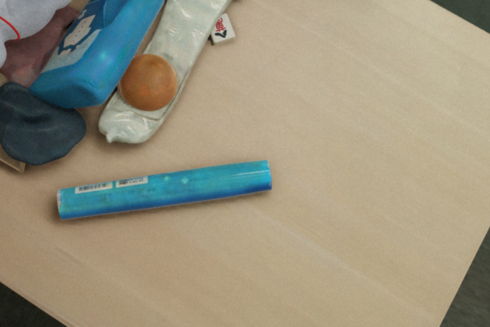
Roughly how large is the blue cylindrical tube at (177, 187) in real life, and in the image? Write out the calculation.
True size ≈ 29.0 cm
Endpoints: (57, 205), (271, 174)
Size in pixels = √((271 − 57)² + (205 − 174)²) = 216 px
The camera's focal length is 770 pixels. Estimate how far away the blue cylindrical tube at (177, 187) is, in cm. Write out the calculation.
Depth = focal length × true size ÷ size in pixels = 770 × 29.0 ÷ 216 = 103.4 cm
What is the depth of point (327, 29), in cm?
119.5
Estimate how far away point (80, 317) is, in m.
1.027
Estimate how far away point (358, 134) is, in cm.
113.8
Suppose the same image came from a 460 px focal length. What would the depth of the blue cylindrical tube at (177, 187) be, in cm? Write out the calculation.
Depth = focal length × true size ÷ size in pixels = 460 × 29.0 ÷ 216 = 61.8 cm
